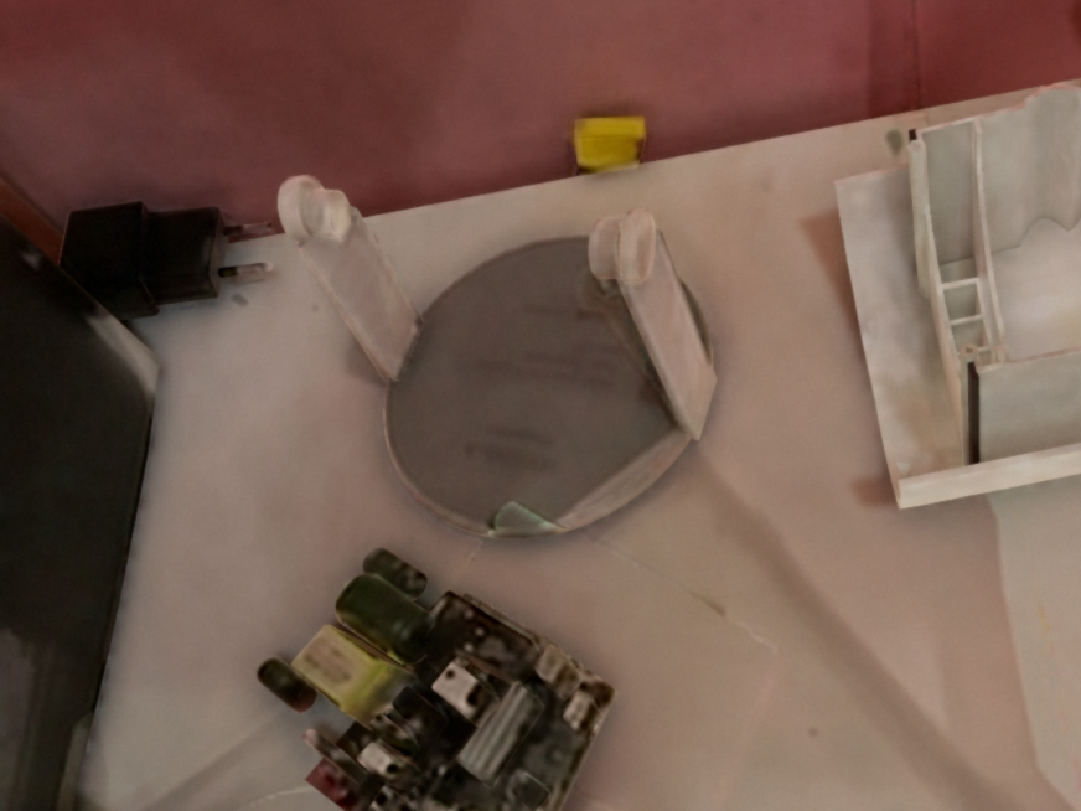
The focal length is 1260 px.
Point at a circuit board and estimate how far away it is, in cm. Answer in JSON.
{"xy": [466, 760], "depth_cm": 32.6}
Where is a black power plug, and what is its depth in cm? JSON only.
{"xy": [113, 253], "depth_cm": 41.2}
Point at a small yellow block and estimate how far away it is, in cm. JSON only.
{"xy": [622, 137], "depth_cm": 39.6}
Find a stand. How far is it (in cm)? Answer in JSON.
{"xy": [605, 375], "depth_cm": 36.6}
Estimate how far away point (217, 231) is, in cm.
41.8
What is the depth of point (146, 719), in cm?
36.7
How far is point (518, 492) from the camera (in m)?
0.36
